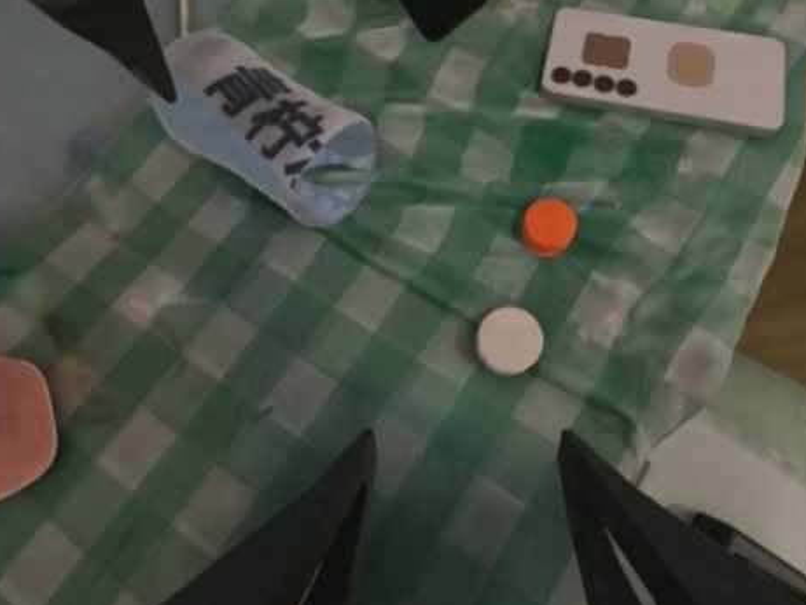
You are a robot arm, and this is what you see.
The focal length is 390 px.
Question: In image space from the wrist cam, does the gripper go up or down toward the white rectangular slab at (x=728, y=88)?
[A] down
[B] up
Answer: [B] up

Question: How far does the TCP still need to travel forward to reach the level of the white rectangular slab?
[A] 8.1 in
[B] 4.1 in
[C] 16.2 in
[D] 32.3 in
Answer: [A] 8.1 in

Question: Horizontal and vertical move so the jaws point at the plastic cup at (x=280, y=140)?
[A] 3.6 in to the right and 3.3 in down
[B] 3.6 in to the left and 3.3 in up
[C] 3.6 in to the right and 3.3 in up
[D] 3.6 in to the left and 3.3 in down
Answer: [B] 3.6 in to the left and 3.3 in up

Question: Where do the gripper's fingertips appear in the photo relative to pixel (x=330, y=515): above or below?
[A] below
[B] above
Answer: [B] above

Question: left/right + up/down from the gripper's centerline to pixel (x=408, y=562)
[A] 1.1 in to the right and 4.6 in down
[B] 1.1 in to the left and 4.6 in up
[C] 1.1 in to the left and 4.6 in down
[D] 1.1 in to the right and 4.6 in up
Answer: [C] 1.1 in to the left and 4.6 in down

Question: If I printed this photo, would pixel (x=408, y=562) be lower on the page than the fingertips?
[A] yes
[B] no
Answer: [A] yes

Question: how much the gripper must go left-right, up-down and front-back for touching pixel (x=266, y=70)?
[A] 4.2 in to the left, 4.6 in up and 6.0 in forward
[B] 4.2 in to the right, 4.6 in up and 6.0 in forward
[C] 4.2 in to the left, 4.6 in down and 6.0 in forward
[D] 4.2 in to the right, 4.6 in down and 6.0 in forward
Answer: [A] 4.2 in to the left, 4.6 in up and 6.0 in forward

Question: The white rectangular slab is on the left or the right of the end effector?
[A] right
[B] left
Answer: [A] right

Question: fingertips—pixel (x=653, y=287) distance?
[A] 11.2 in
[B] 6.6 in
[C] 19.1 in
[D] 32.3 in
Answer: [B] 6.6 in

